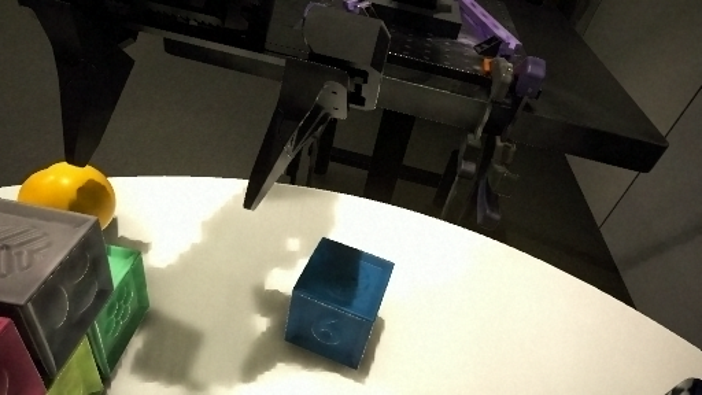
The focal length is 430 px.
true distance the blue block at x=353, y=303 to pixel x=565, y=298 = 8.6 inches.
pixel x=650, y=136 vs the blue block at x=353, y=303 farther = Pixel x=650, y=136.
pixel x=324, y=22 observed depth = 7.6 inches.
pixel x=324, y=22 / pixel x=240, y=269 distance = 8.3 inches.
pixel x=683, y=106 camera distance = 57.8 inches.
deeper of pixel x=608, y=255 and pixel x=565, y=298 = Pixel x=608, y=255.
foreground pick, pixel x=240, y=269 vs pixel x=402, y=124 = Pixel x=240, y=269.
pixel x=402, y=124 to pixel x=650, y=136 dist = 15.2 inches.
